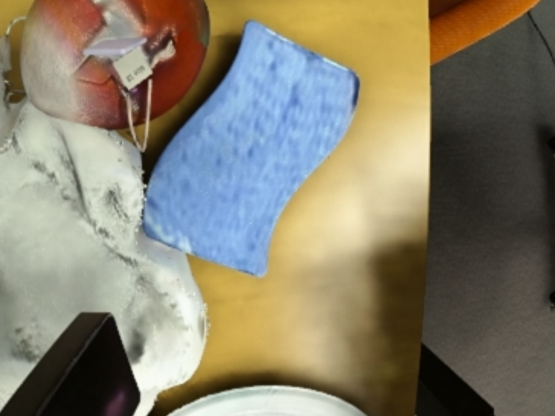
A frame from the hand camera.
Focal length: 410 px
**Point 532,197: how much farther than point 301,227 in mm? Spell it out.**
Eight hundred seventy-one millimetres.

**For the log: distance between point 473,192 and point 532,197 in mm? Spell it out.**
Two hundred thirty-four millimetres.

**Give me the range from the camera to point 442,285. [mm] Spell it out.**
One thousand sixty-nine millimetres.

**Find the distance between point 305,43 and the camera. [mm] Spell it out.**
One hundred ninety-nine millimetres.

**Give an estimate of the distance between point 305,43 and point 301,227. [mm] Spell it out.**
Ninety-five millimetres.

